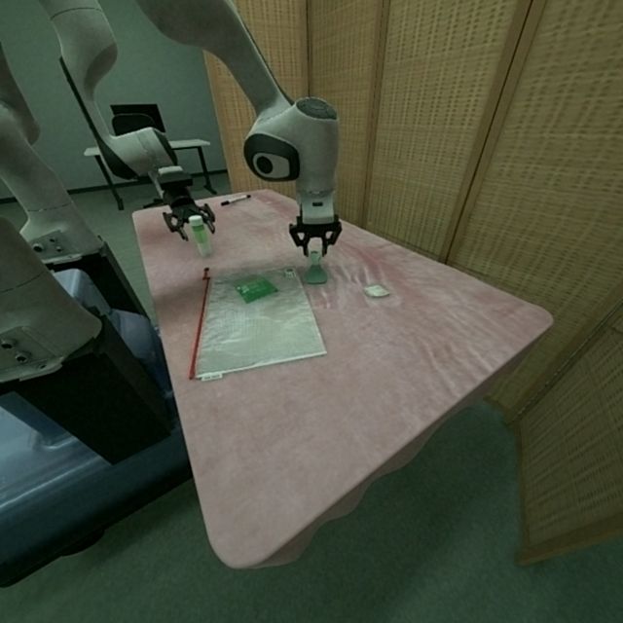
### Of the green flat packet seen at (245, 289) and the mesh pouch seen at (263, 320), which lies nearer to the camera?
the mesh pouch

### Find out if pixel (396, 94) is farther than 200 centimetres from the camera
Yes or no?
no

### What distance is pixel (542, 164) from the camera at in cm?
70.1 centimetres

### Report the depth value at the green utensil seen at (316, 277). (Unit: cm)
66.4 centimetres

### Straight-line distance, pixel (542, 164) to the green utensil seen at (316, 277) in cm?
70.5 centimetres

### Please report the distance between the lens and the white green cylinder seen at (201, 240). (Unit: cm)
75.4 centimetres

